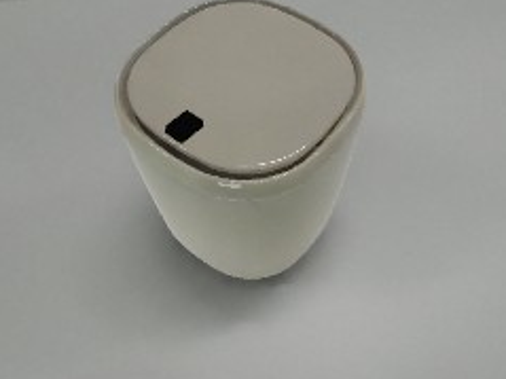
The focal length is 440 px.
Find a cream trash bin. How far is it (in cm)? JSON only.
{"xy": [240, 140], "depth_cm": 22.1}
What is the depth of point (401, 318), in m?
0.327
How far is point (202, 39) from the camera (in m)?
0.252
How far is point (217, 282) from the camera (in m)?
0.339
